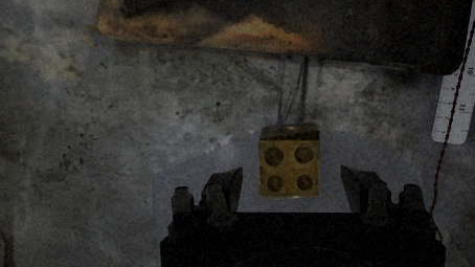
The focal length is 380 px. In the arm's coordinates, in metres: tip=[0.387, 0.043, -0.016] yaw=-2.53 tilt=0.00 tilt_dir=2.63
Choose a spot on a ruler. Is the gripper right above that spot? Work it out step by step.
Ruler: at (460, 120)
Where the gripper would land: (290, 157)
Error right in the image ≈ 0.118 m
Error up in the image ≈ 0.024 m
Image right, in the arm's axes = (cos(yaw), sin(yaw)) = (cos(-2.53), sin(-2.53)) = (-0.819, -0.574)
Image up, in the arm's axes = (-sin(yaw), cos(yaw)) = (0.574, -0.819)
Move = error right * image right + error up * image up = 0.118 * (-0.819, -0.574) + 0.024 * (0.574, -0.819) = (-0.083, -0.087) m
Goal = tip + move = (0.387, 0.043) + (-0.083, -0.087) = (0.304, -0.044) m
Distance to move = sqrt((-0.083)^2 + (-0.087)^2) = 0.120 m
Lined up (within 0.02 m)? 0.120 >= 0.02, so no
